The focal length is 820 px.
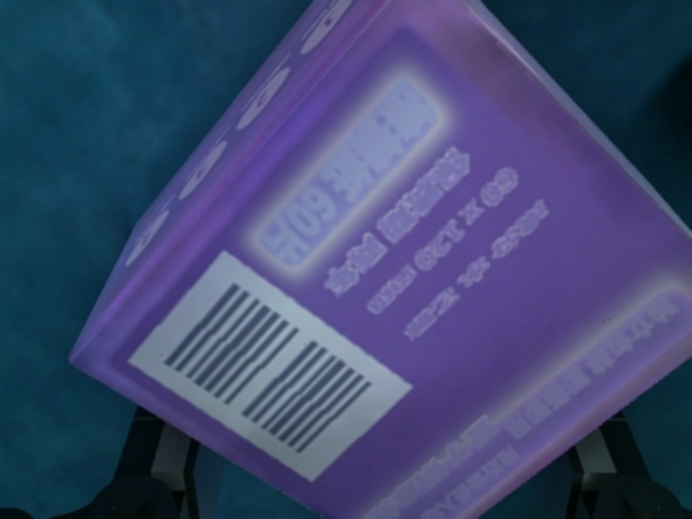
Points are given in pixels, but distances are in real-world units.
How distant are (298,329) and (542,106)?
0.043m

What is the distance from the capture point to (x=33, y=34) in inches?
5.33

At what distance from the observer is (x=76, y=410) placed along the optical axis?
174 millimetres

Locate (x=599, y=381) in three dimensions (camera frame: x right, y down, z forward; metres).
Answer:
(0.037, 0.018, 0.118)

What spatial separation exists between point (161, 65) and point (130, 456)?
6.6cm

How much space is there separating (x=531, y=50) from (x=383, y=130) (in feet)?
0.174

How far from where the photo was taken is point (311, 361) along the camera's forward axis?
0.377 ft

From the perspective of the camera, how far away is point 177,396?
0.117m

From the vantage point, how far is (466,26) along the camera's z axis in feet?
0.304

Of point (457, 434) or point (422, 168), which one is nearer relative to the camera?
point (422, 168)

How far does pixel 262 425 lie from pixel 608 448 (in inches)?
2.32

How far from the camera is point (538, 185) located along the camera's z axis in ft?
0.337

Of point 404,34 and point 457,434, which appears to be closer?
point 404,34

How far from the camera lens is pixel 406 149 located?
0.327 ft

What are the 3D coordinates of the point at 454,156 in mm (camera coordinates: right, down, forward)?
(13, -13, 100)

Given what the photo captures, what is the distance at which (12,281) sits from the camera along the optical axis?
15.8 centimetres

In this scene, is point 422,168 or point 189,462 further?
point 189,462
